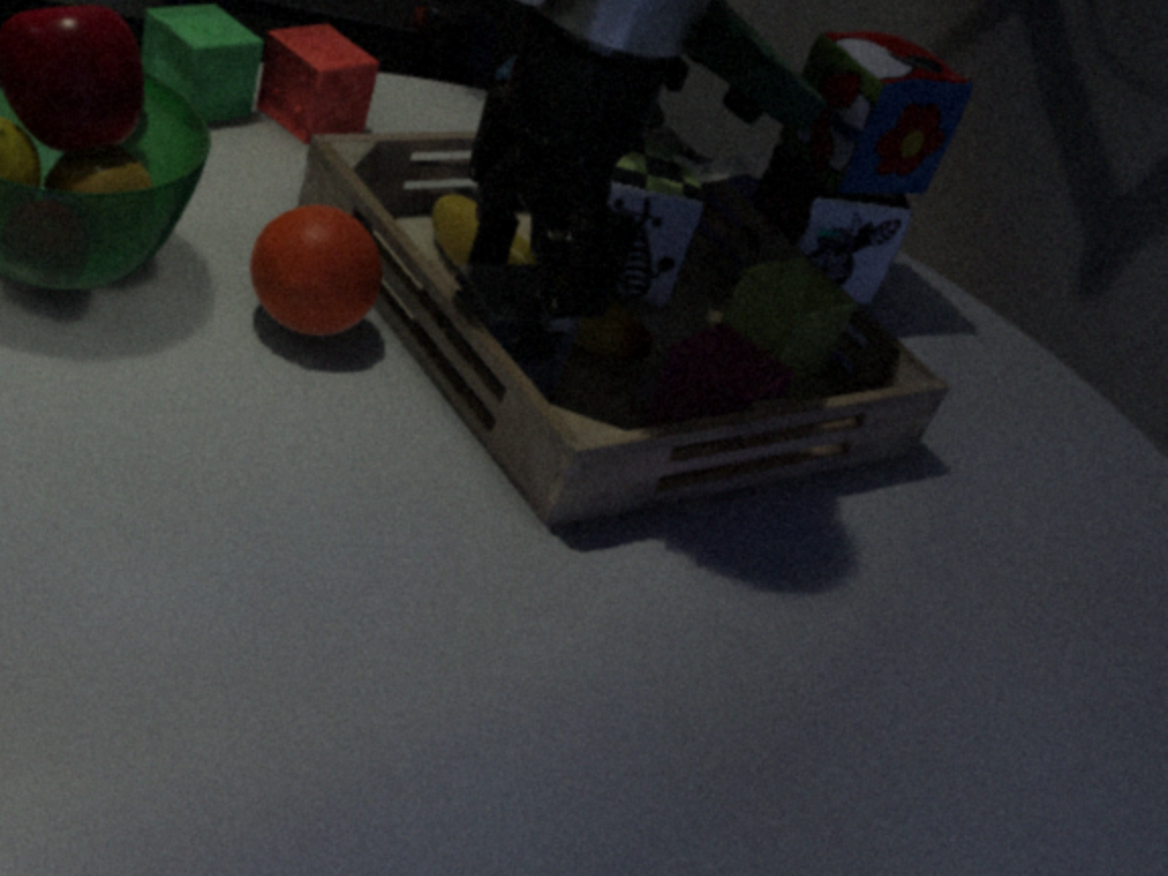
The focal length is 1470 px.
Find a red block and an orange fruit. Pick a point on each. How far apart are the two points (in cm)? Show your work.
Red block: at (303, 72), depth ≈ 95.4 cm
Orange fruit: at (334, 261), depth ≈ 77.2 cm
Gap in the image plane ≈ 16.9 cm
Depth gap = 95.4 - 77.2 = 18.2 cm
Distance = √(gap in the image plane² + depth gap²) = √(16.9² + 18.2²) = 24.8 cm
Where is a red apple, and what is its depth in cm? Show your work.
Position in the image: (68, 104)
Edge pixels: (2, 89), (141, 65)
Size in the image = √((141 - 2)² + (89 - 65)²) = 141 px
True size ≈ 7.2 cm
Distance = focal length · true size / size in the image = 1470 · 7.2 / 141 = 75.1 cm
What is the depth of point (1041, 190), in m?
1.579
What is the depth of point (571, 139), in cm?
70.8
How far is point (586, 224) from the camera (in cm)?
71.0
